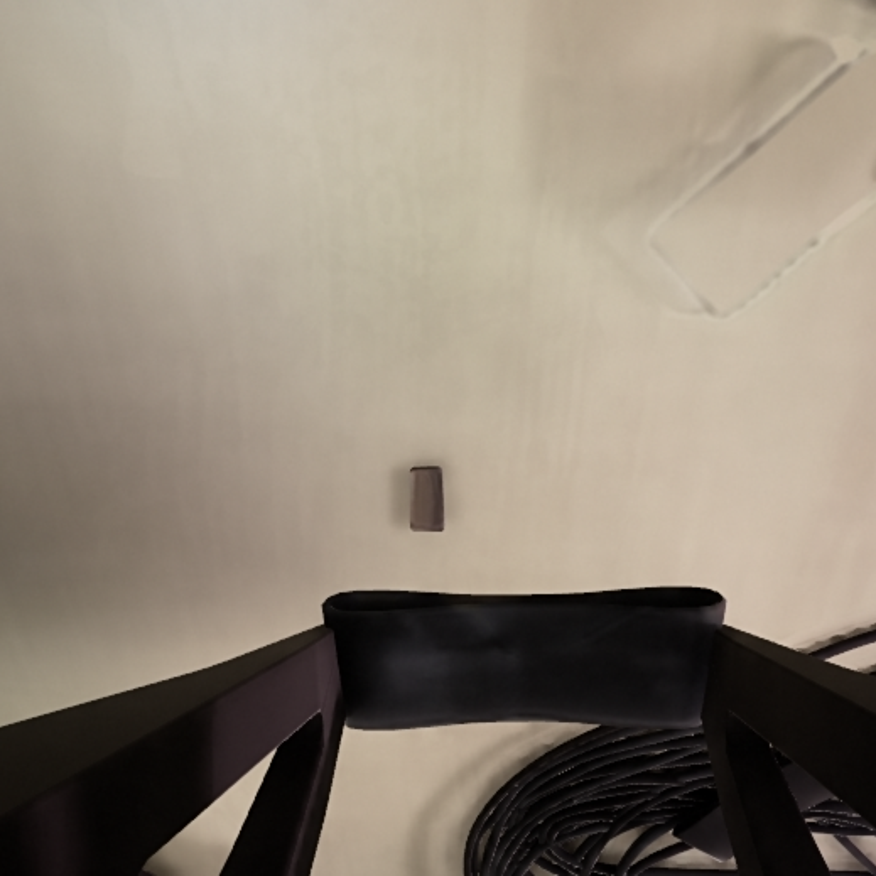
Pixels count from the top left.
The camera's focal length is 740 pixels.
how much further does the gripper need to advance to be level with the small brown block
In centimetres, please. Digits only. 8.0
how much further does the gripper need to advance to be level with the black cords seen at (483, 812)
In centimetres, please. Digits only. 10.6
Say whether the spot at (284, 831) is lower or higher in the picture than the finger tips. lower
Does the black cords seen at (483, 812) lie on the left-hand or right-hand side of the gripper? left
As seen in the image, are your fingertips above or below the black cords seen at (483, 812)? above
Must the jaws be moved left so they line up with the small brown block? yep
